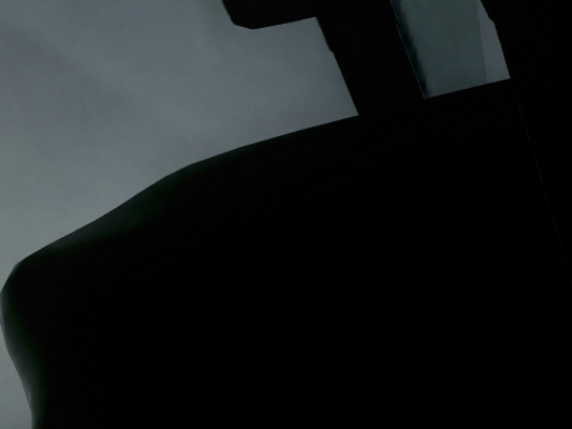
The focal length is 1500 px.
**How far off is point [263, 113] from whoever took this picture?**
124.5cm

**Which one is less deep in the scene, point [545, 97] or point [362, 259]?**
Point [545, 97]

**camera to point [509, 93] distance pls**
108.1cm

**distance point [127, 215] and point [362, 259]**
21.3cm

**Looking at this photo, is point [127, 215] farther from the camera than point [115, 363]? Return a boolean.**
True

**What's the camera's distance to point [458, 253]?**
84.7cm

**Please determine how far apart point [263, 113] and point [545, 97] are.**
69.4cm

